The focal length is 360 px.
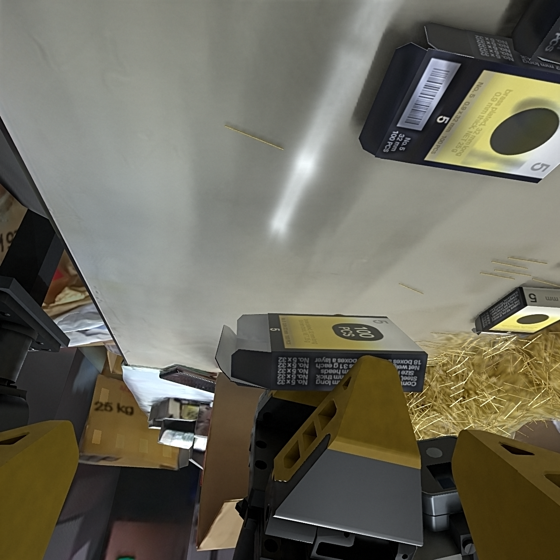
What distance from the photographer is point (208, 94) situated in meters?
0.16

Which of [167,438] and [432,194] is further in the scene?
[167,438]

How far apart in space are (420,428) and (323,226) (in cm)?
43.9

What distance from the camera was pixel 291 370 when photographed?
0.15 metres

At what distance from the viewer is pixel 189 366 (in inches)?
25.94

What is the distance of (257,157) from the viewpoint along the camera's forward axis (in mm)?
196

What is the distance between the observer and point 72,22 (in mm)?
140

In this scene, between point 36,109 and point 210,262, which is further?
point 210,262

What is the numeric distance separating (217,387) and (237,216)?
465 millimetres

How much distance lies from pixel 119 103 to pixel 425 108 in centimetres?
13.9

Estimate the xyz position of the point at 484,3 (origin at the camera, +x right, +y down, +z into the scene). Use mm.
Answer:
(72, -97, 126)

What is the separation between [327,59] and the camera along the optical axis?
0.15 m

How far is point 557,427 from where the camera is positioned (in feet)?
2.12

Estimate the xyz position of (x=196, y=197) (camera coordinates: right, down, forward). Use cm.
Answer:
(-5.3, -5.3, 22.9)

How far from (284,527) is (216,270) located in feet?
0.70

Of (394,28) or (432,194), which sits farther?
(432,194)

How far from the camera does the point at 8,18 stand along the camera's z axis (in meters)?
0.14
